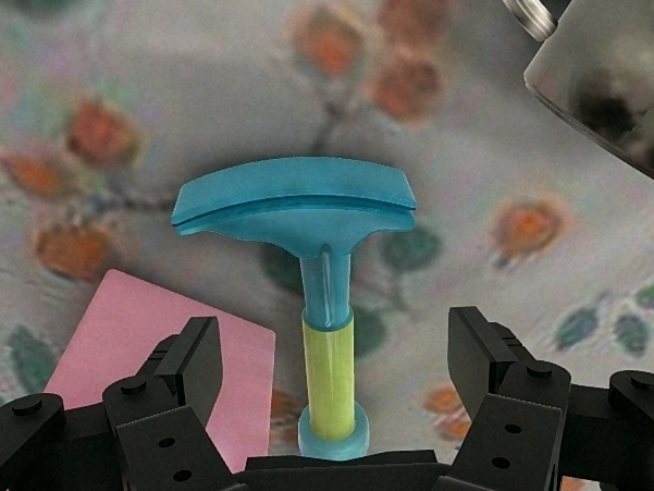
Query: Report the depth value at the point at (1,454). Use millimetres.
Result: 88 millimeters.
Query: What is the depth value of the point at (579,108), in millimetres?
Result: 114 millimeters.
Query: camera to the point at (621,100) distance pls
Use millimetres.
Result: 108 millimeters.
Query: If I drew a straight line from the point at (621,100) to the point at (575,70), how long would it be, in millimetres?
Result: 14 millimeters.
Query: Pick the farther one: the point at (32,437) or the point at (575,70).
Result: The point at (575,70).
Query: From where this photo was taken, how far away is the point at (398,481), in millimetres?
Result: 79 millimeters.
Query: depth from camera for the point at (544,102)
Use millimetres.
Result: 124 millimeters.
